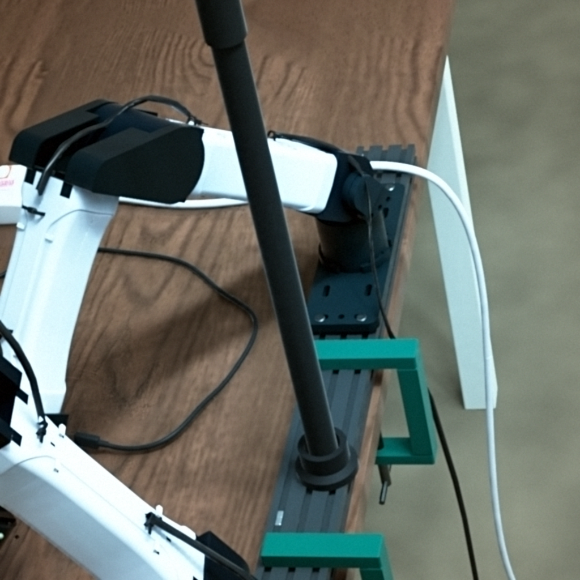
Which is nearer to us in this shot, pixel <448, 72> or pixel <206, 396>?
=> pixel <206, 396>
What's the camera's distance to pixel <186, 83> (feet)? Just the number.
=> 7.0
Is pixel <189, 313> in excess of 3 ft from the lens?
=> yes
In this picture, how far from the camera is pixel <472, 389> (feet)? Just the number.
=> 8.9
